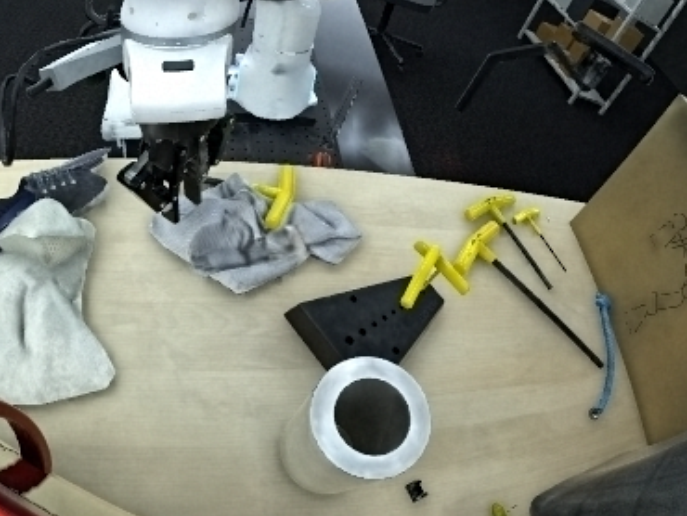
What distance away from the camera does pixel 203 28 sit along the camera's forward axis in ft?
0.861

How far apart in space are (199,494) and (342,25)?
1281 mm

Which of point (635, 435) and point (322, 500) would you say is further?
point (635, 435)

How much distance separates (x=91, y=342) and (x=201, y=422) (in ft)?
0.493

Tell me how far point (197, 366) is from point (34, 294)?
205 mm

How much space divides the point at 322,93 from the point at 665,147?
2.350 ft

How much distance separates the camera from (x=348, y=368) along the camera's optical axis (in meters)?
0.345

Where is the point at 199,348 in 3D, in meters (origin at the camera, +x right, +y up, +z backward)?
(-0.161, -0.100, -0.477)

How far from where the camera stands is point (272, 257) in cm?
56.6

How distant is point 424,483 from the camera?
1.501ft

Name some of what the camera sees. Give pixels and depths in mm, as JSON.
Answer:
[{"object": "dark grey sneaker", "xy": [84, 197], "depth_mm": 508}, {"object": "white cloth", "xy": [30, 342], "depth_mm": 394}, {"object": "grey cloth", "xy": [246, 260], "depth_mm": 553}, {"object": "silver metal cylinder", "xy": [377, 405], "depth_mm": 383}]

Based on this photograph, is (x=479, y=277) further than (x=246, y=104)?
No

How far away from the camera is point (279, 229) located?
584mm

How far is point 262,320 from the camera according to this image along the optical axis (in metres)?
0.518

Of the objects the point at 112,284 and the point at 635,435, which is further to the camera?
the point at 635,435

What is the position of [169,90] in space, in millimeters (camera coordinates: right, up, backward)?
(-109, 108, -256)

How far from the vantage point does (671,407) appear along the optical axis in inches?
21.17

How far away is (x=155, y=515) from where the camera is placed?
36.4 centimetres
